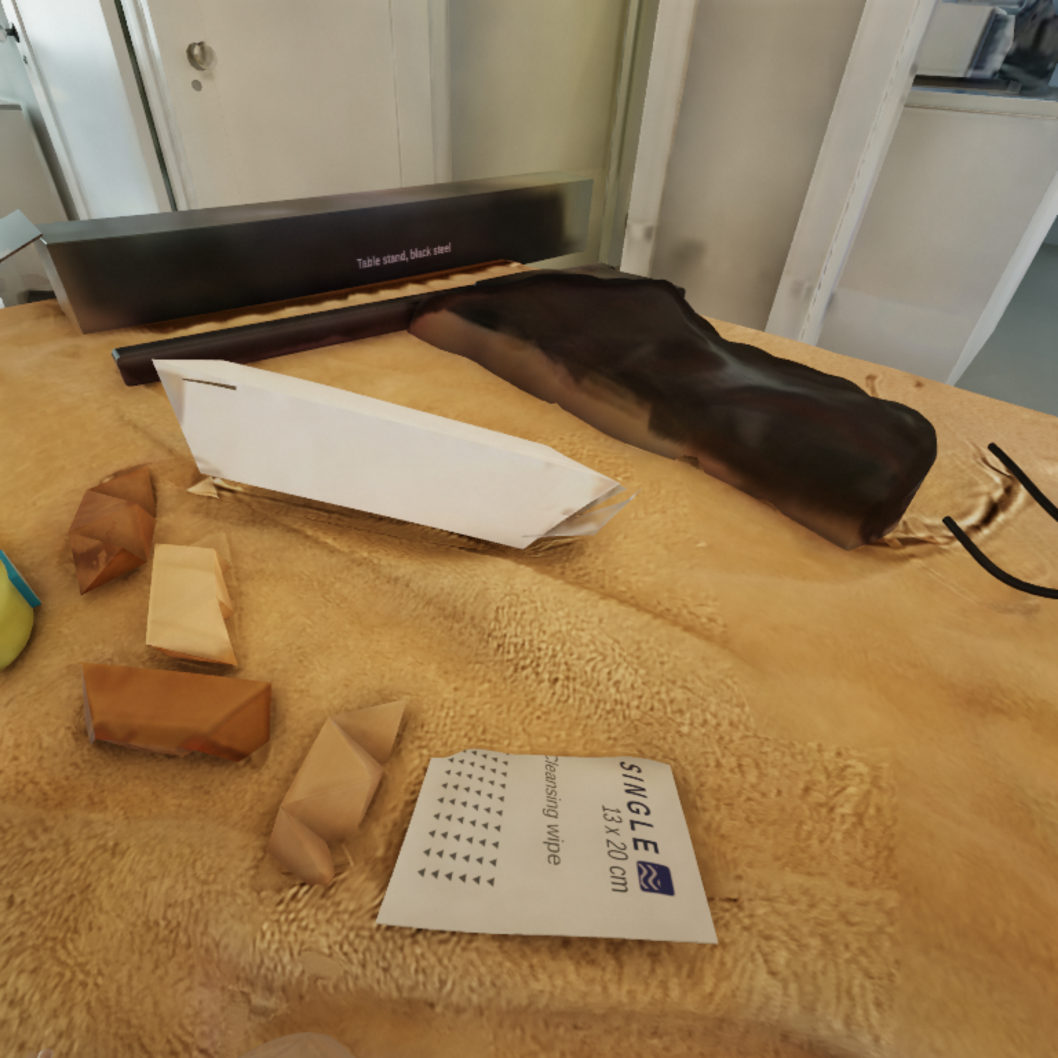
Guess how far the long black box @ (121, 251) is from the lens. Use inches. Tell me briefly. 17.2 in, roughly.
I need the length of the long white package @ (334, 433). Use inches. Answer in a sentence. That's around 7.6 in.
Pick the nearer of the pale faceted block @ (196, 619) and the light brown faceted block @ (318, 794). Answer in a sentence. The light brown faceted block sits closer.
